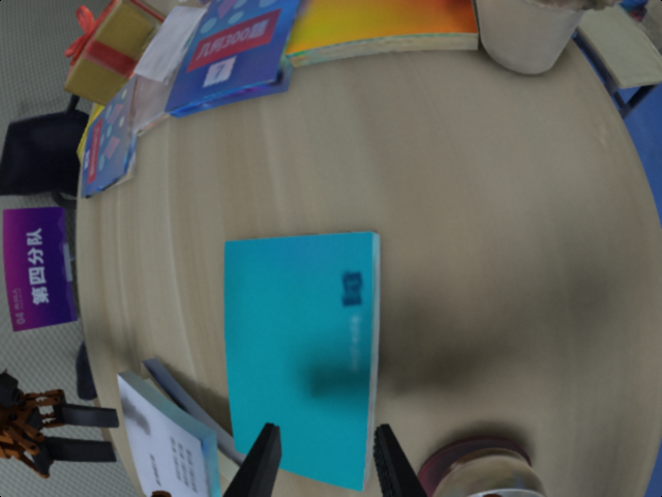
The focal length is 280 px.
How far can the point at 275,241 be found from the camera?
0.654 feet

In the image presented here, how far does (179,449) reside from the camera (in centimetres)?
18.0

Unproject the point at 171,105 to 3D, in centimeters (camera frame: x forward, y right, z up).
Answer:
(26.7, -18.7, 16.8)

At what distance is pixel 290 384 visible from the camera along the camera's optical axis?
18.9 centimetres

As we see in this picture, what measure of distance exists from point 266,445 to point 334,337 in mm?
86

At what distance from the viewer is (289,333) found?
0.191m

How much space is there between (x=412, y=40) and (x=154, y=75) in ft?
1.121

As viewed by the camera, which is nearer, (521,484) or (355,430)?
(521,484)

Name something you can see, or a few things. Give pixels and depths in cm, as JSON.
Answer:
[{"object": "teal book", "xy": [297, 384], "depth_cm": 18.6}, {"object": "white booklet", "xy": [164, 446], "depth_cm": 18.9}, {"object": "blue patterned book", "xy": [109, 134], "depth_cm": 34.9}]

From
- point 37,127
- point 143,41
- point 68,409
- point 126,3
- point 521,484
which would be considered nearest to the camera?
point 521,484

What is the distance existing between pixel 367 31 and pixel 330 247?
177 millimetres

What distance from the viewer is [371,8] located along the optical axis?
181 millimetres

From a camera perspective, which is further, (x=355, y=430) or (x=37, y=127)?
(x=37, y=127)

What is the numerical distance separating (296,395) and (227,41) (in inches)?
13.76

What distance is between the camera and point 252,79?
0.716 feet

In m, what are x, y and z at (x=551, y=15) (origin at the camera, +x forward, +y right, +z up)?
(0.084, 0.122, 0.129)

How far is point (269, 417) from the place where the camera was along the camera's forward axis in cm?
19.4

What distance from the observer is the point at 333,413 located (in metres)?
0.175
